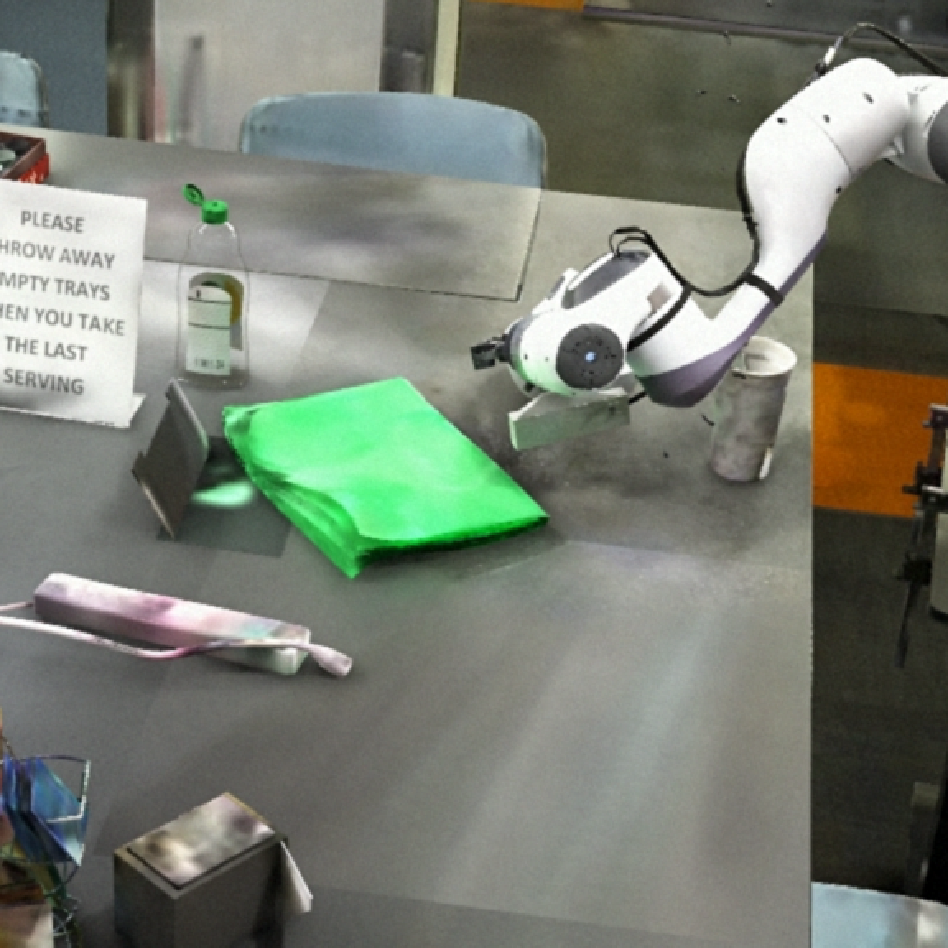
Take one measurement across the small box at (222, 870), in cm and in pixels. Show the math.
Physical span ≈ 15.7 cm
Edge pixels: (113, 919), (287, 842)
Span in the image = √((287 - 113)² + (919 - 842)²) = 190 px
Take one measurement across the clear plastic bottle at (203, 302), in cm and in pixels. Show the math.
Physical span ≈ 8.2 cm
Edge pixels: (177, 302), (248, 304)
Span in the image = √((248 - 177)² + (304 - 302)²) = 71 px
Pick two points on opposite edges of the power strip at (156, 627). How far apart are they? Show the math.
Physical span ≈ 32.5 cm
Edge pixels: (31, 600), (348, 669)
Span in the image = √((348 - 31)² + (669 - 600)²) = 324 px
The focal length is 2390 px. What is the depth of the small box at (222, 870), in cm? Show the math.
Depth = focal length × physical span / span in the image = 2390 × 15.7 / 190 = 197.5 cm
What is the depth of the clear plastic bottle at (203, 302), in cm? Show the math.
Depth = focal length × physical span / span in the image = 2390 × 8.2 / 71 = 276.0 cm
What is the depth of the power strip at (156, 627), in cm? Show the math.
Depth = focal length × physical span / span in the image = 2390 × 32.5 / 324 = 239.7 cm
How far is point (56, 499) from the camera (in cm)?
255.4
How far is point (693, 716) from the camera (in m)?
2.296
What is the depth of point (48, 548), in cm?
247.0
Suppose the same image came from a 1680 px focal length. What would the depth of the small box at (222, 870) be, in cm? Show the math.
Depth = focal length × physical span / span in the image = 1680 × 15.7 / 190 = 138.8 cm
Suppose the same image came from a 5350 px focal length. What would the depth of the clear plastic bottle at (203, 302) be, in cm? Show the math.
Depth = focal length × physical span / span in the image = 5350 × 8.2 / 71 = 617.9 cm
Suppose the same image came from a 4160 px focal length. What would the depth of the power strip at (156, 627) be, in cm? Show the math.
Depth = focal length × physical span / span in the image = 4160 × 32.5 / 324 = 417.3 cm
